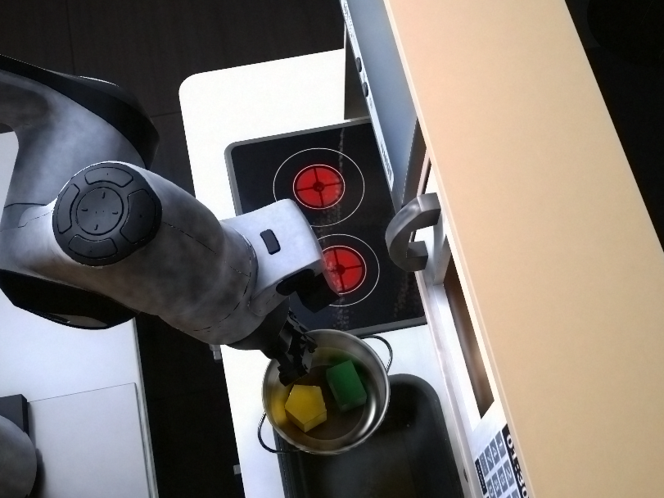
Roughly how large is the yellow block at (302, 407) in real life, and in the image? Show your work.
True span ≈ 4.2 cm
Opposite edges: (284, 412), (324, 402)
Apparent span = √((324 - 284)² + (412 - 402)²) = 41 px
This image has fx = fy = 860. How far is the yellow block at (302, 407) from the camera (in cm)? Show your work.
Distance from the camera = focal length · true span / apparent span = 860 · 4.2 / 41 = 88.1 cm
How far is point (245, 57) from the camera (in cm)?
178.5
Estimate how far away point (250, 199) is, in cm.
101.4
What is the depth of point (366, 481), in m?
0.952
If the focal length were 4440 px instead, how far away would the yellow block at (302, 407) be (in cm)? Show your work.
Distance from the camera = focal length · true span / apparent span = 4440 · 4.2 / 41 = 454.8 cm
